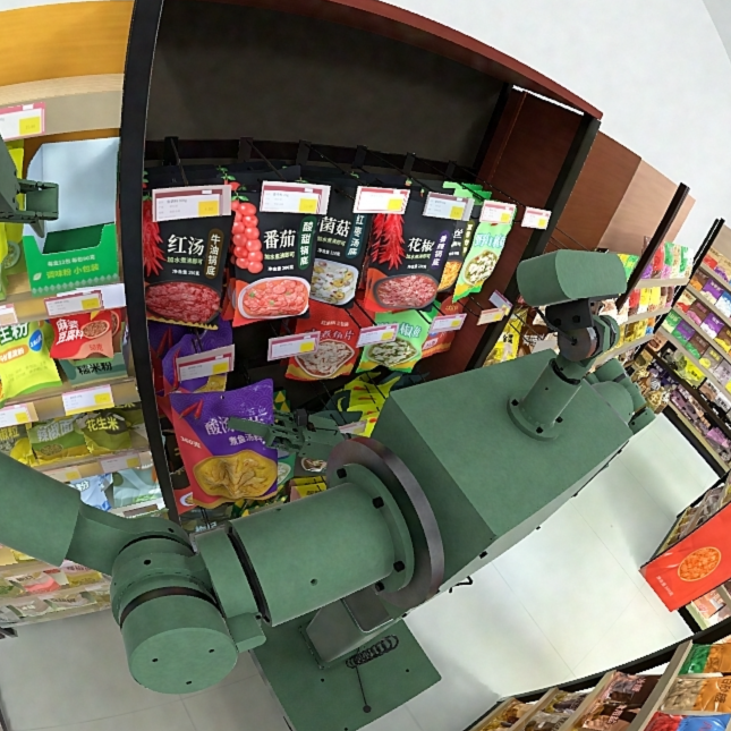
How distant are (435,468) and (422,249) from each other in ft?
1.679

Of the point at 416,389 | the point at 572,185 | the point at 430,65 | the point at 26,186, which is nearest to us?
the point at 26,186

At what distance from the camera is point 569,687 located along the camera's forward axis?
1025 millimetres

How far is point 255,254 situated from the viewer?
628 mm

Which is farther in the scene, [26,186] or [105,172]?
[105,172]

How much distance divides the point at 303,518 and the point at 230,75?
74.4 centimetres

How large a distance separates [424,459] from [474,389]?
0.113 m

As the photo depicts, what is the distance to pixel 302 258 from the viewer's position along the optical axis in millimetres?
665

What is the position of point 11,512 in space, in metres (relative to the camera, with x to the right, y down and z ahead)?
(-0.277, 0.116, 0.227)

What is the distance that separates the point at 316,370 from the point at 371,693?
1103mm

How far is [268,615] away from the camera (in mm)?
329

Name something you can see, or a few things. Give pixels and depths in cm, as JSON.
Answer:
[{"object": "price tag holder", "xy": [223, 356], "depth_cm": 66.6}]

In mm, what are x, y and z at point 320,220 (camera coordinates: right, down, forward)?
(-74, -235, 640)

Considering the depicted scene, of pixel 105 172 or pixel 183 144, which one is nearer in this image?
pixel 105 172

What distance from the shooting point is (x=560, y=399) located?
0.387 metres

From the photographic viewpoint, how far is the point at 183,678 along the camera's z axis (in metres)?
0.234

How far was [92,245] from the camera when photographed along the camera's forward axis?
543 mm

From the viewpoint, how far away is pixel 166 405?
77.5cm
